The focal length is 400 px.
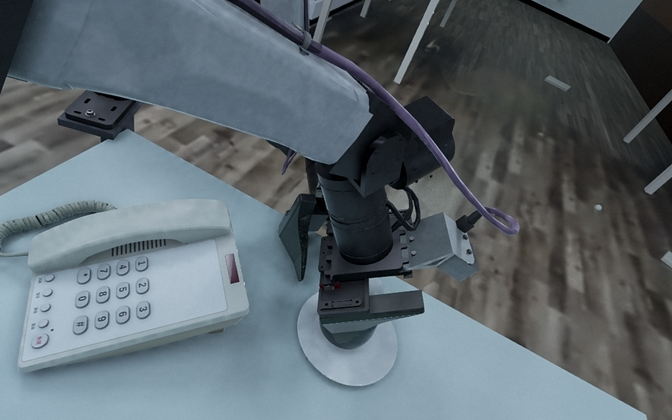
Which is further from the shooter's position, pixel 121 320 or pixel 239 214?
pixel 239 214

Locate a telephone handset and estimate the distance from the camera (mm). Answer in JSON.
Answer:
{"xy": [107, 226], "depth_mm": 431}

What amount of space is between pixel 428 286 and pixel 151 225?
1403mm

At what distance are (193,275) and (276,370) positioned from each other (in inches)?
5.60

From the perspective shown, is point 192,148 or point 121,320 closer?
point 121,320

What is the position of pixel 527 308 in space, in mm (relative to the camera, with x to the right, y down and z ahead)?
(848, 435, 1777)

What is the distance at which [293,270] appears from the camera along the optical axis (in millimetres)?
562

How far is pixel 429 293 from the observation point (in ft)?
5.405

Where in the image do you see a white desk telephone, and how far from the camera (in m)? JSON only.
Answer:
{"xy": [175, 296], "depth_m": 0.421}

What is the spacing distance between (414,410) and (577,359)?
5.040 feet

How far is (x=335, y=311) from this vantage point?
14.94 inches

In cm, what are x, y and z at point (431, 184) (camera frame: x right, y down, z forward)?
(53.0, -14.0, 222.7)

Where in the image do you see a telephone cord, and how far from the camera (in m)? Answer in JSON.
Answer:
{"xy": [52, 216], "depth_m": 0.487}

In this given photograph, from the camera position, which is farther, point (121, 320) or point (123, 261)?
point (123, 261)

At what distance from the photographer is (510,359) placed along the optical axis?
1.892 ft

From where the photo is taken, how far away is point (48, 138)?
5.148ft

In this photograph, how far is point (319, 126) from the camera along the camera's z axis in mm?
236

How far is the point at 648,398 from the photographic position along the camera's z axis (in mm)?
1632

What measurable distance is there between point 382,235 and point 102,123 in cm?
48.9

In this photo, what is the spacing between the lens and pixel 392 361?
50.2 centimetres
